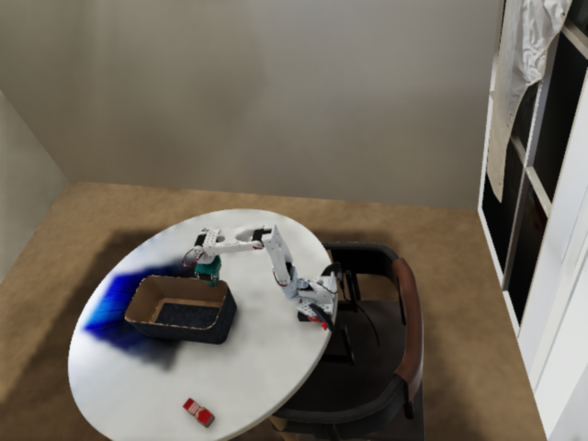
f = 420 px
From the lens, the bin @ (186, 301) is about 1.12 m away.
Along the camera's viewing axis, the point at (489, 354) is 1.59 m out.
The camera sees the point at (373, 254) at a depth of 1.19 m.
